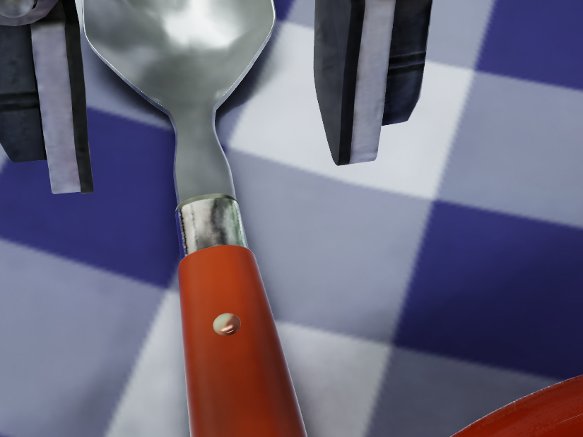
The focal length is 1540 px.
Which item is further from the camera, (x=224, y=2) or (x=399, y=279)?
(x=224, y=2)

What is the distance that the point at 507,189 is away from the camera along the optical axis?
12.50 inches

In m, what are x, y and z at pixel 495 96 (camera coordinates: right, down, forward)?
(0.044, -0.027, 0.336)

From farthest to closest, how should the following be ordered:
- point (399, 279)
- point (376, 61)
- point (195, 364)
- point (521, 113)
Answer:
1. point (521, 113)
2. point (399, 279)
3. point (195, 364)
4. point (376, 61)

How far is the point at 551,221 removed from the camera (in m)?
0.31

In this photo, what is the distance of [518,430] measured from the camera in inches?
8.21

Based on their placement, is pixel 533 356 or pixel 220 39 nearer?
pixel 533 356

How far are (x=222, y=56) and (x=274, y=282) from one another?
6.2 centimetres

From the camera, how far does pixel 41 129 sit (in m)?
0.23

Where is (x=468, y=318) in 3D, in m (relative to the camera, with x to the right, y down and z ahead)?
(0.034, 0.019, 0.294)

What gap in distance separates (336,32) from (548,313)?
9.2cm

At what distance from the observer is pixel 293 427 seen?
264 mm

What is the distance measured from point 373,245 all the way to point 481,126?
42 millimetres

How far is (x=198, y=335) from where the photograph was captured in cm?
27.8

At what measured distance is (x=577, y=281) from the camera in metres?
0.30

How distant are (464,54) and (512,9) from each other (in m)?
0.02

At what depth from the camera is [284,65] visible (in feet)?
1.12

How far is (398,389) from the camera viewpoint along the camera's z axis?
28.3cm

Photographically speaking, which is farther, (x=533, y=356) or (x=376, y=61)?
(x=533, y=356)

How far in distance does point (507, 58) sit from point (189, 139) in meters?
0.08

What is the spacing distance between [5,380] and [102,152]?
60 mm

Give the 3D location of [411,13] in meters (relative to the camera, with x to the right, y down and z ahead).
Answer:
(0.018, -0.030, 0.227)

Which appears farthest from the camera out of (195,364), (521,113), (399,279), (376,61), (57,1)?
(521,113)
